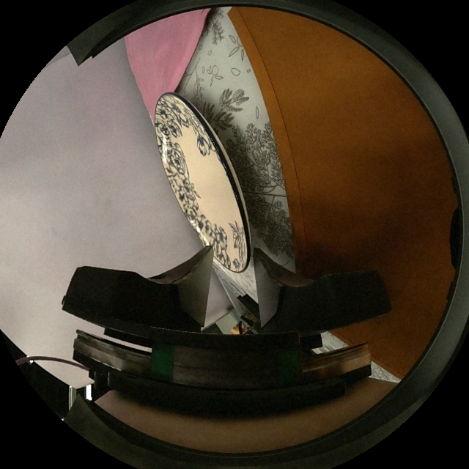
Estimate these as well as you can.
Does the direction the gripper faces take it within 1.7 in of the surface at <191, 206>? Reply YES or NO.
NO
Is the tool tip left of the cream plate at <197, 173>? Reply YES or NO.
NO
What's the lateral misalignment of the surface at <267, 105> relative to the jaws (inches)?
right 0.7
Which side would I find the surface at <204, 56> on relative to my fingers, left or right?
left
